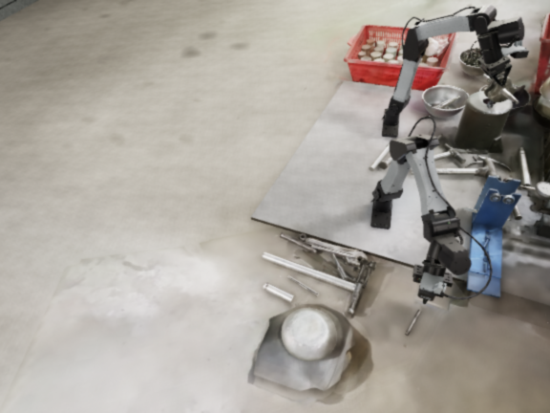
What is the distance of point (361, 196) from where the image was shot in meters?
1.600

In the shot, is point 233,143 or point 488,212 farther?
point 233,143

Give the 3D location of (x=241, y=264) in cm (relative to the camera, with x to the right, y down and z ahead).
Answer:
(-12.7, 21.3, 144.5)

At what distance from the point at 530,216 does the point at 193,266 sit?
122.4 cm

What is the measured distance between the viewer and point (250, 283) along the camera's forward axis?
4.557ft

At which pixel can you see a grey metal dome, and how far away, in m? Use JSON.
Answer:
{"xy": [308, 336], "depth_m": 1.187}

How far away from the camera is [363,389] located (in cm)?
113.9

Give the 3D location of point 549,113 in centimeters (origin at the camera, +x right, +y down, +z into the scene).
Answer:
(111.9, -38.2, 171.0)

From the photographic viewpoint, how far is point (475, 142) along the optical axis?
65.77 inches

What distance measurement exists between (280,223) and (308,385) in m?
0.610

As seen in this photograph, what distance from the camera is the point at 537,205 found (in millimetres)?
1509

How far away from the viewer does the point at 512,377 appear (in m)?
1.141

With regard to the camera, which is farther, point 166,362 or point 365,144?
point 365,144

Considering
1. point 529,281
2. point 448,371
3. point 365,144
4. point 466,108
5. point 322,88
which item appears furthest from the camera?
point 322,88

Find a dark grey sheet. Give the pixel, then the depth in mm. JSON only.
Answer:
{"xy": [315, 372], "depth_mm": 1150}

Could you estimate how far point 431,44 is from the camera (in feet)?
6.894

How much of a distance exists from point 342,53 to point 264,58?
0.463 m

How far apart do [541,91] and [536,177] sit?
392 mm

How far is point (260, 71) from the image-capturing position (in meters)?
2.335
